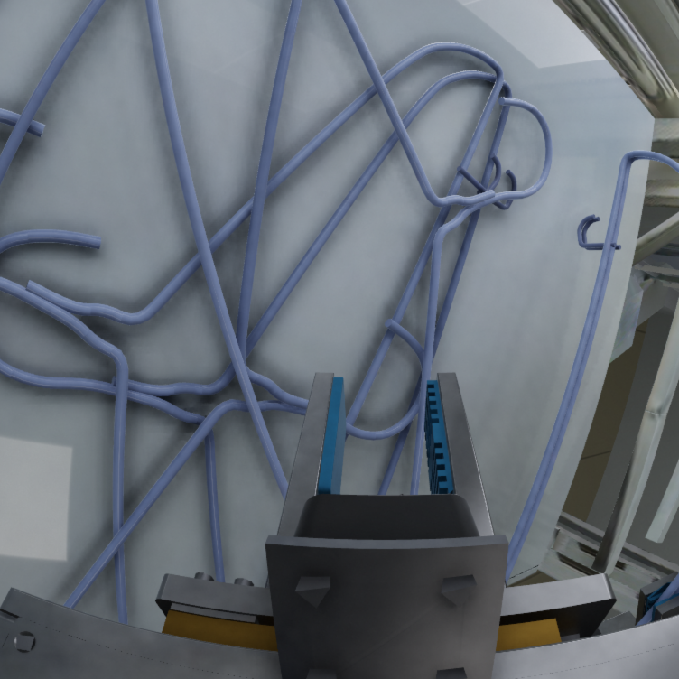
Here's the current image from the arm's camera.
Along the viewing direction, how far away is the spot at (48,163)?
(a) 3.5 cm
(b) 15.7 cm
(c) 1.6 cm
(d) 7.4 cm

b

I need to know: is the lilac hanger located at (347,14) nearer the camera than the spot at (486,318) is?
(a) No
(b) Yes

b

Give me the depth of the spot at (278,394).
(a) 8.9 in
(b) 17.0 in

a

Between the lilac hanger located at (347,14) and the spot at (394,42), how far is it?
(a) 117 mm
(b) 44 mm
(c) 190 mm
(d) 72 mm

b

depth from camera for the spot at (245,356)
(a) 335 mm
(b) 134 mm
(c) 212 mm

c

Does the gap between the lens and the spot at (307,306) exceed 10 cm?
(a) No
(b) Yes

b

